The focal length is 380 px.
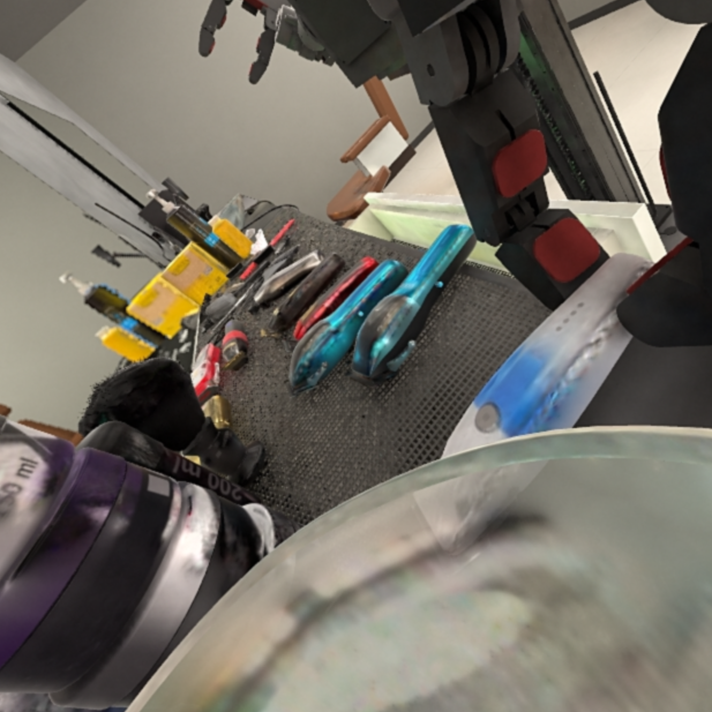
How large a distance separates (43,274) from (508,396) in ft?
2.548

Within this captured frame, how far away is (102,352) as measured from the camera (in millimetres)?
624

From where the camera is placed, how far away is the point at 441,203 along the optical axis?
0.536 metres

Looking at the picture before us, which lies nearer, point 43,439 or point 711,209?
point 711,209

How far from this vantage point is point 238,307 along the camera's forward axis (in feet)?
2.846

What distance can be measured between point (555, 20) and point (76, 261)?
1085 mm

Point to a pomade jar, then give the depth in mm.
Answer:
(88, 617), 191 mm

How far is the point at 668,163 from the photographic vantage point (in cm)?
9.4

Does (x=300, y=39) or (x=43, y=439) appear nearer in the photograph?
(x=43, y=439)

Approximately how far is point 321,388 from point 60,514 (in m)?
0.244

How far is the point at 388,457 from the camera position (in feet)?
0.946

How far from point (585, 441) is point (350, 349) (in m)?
0.339

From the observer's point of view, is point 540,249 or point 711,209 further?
point 540,249

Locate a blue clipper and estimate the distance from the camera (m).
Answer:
[387, 345], 0.314 m

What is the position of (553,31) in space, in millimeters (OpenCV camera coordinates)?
(412, -672, 631)

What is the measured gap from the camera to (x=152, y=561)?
206 mm

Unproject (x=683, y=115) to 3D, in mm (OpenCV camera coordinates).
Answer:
(88, -64, 81)

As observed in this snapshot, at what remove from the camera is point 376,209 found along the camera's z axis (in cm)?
77.5

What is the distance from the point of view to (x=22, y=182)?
3.089ft
